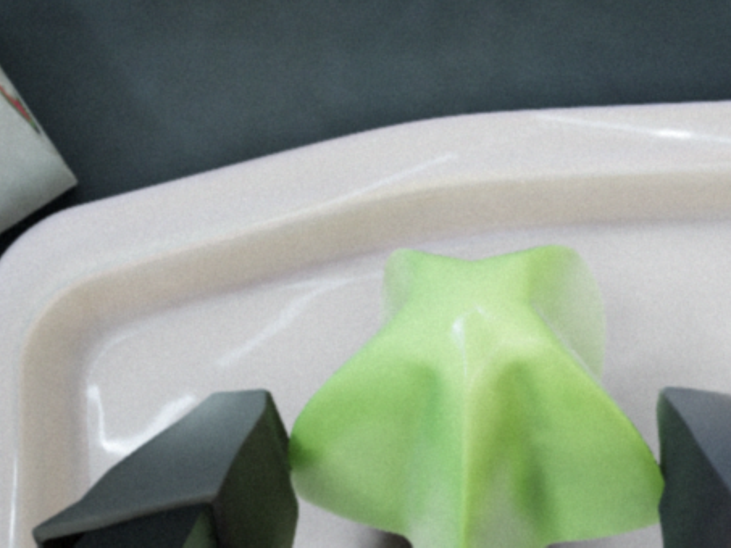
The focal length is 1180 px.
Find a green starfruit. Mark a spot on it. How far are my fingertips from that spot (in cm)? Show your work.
Where the fingertips would meet: pixel (477, 414), depth ≈ 15.2 cm
Green starfruit: pixel (473, 357), depth ≈ 12.1 cm
Forward = object depth − fingertip depth = 12.1 − 15.2 = -3.1 cm
Right of the fingertips ≈ 0.0 cm
Down from the fingertips ≈ -1.1 cm
Straight-line distance = √(forward² + right² + down²) = √((-3.1)² + 0.0² + (-1.1)²) = 3.3 cm
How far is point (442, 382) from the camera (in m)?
0.12
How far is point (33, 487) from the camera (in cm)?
17.7
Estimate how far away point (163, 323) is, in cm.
19.4
